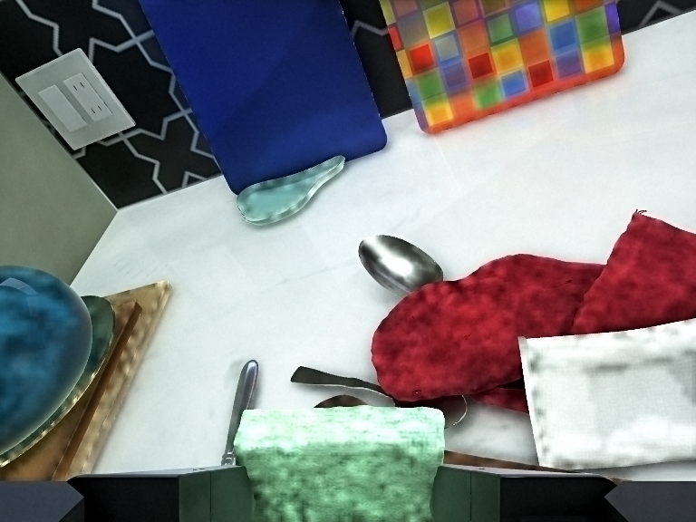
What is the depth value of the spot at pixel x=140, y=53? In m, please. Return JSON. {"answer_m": 0.728}
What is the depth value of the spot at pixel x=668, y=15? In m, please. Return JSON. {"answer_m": 0.643}
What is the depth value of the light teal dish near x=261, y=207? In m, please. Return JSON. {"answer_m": 0.708}
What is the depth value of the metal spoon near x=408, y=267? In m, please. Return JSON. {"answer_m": 0.498}
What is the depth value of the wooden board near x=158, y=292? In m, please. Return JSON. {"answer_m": 0.648}
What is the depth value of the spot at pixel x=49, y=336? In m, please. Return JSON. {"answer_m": 0.489}
